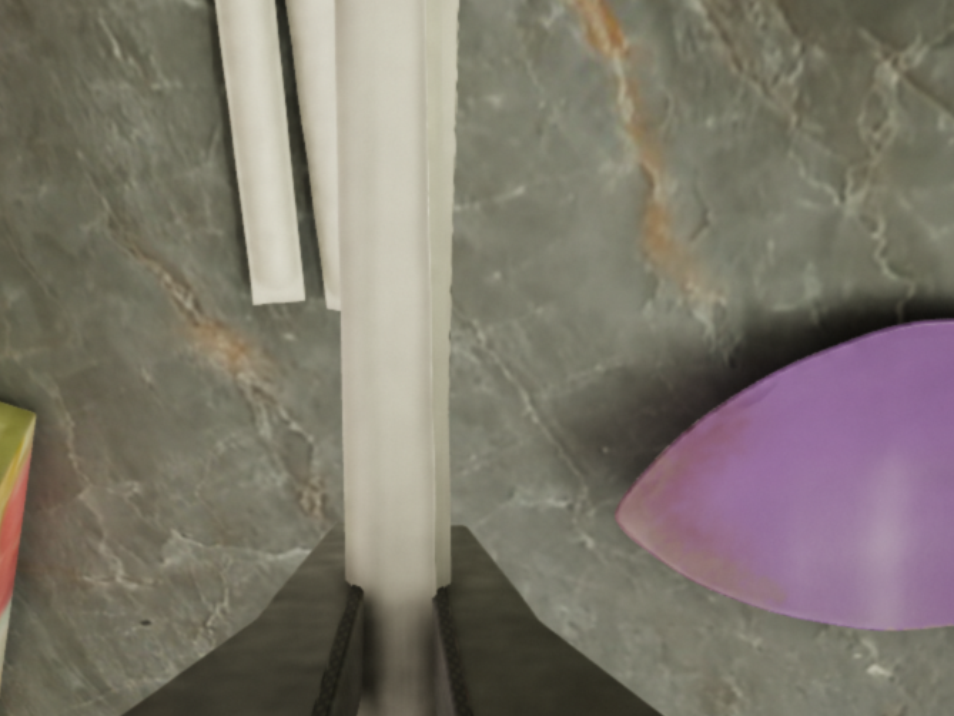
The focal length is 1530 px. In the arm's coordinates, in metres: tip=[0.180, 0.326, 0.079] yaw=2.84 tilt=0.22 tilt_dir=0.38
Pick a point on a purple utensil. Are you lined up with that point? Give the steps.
Purple utensil: at (830, 502)
Spot straight below the gripper: (547, 7)
Offset right in the image ≈ 0.066 m
Offset up in the image ≈ -0.099 m
Image right, in the arm's axes = (cos(yaw), sin(yaw)) = (cos(2.84), sin(2.84)) = (-0.955, 0.297)
Image up, in the arm's axes = (-sin(yaw), cos(yaw)) = (-0.297, -0.955)
Move = offset right × image right + offset up × image up = 0.066 × (-0.955, 0.297) + (-0.099) × (-0.297, -0.955) = (-0.034, 0.114) m
New position = tip + move = (0.180, 0.326) + (-0.034, 0.114) = (0.146, 0.440) m
Distance to move = √((-0.034)² + 0.114²) = 0.119 m
Lined up (within 0.02 m)? 0.119 ≥ 0.02, so no
